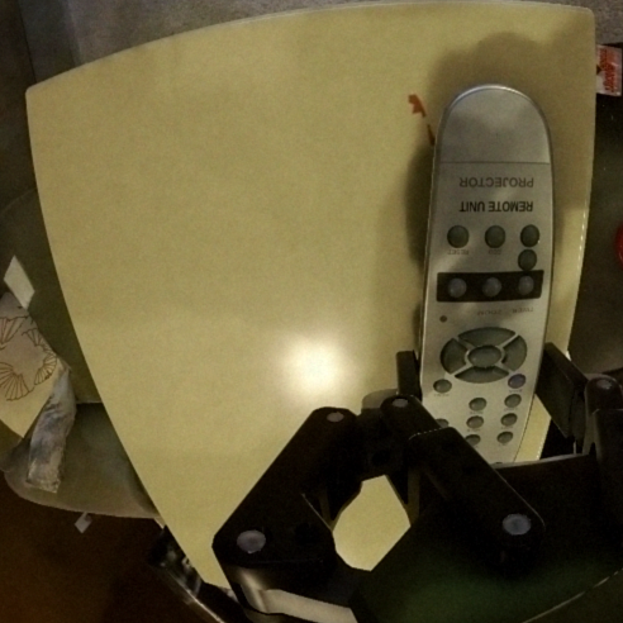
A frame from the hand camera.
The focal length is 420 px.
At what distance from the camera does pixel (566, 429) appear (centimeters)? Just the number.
12.0
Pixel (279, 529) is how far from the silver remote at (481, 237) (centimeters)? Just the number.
9.6
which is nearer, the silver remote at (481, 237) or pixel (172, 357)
silver remote at (481, 237)
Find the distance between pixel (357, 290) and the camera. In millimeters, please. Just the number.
166
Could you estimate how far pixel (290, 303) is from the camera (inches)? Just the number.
6.9
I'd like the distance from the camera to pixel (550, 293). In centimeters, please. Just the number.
12.3
